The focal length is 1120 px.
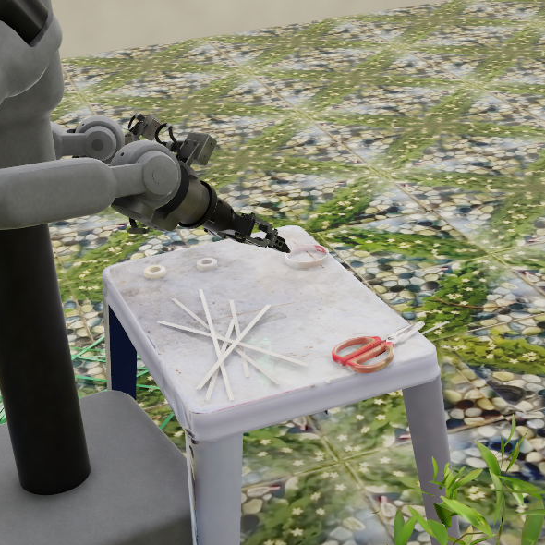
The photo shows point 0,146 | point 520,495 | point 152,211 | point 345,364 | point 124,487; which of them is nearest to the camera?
point 520,495

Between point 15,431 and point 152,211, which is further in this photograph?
point 15,431

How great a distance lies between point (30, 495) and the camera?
6.545ft

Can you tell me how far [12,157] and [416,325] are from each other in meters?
0.74

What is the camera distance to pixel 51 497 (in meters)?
1.99

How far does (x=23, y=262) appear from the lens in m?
1.80

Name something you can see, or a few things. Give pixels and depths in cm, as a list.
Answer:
- red scissors [404, 333]: 193.7 cm
- thin white ring [310, 248]: 229.7 cm

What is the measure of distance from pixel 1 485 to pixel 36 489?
3.22 inches

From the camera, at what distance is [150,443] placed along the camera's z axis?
6.945 feet

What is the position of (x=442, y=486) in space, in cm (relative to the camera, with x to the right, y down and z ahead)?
(23.3, 29.4, 153.6)

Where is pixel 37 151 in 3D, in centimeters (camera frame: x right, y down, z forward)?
(-35.8, -18.5, 171.4)

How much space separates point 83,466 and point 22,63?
828 mm

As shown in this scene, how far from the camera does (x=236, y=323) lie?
202.7cm

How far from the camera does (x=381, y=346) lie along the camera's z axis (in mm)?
1892

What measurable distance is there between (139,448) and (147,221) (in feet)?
2.32

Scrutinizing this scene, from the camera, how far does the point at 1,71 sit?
4.749ft

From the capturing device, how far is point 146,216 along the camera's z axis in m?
1.51
